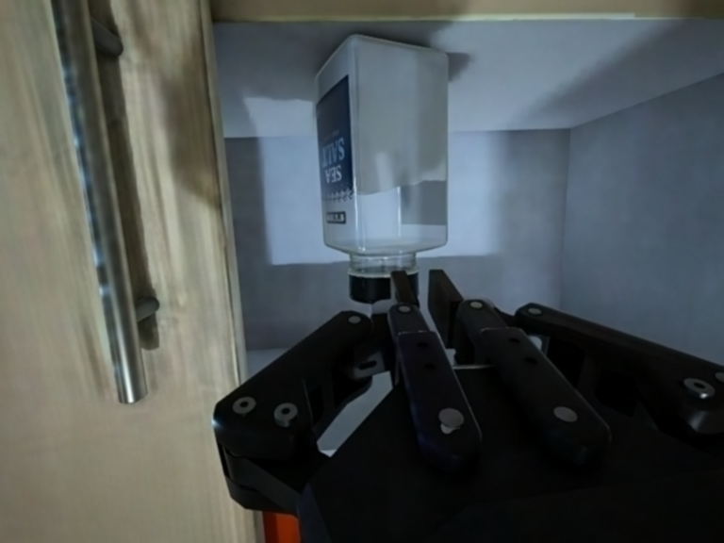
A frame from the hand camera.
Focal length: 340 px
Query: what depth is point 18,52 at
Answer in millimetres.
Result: Close to 163 mm.
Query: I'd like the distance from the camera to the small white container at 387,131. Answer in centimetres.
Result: Roughly 21 cm.
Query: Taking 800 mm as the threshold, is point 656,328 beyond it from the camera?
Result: no
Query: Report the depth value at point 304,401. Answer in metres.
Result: Point 304,401 sits about 0.08 m away.
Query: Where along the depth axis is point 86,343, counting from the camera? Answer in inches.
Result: Estimated at 7 in.
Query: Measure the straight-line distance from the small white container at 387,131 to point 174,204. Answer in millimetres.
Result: My estimate is 129 mm.
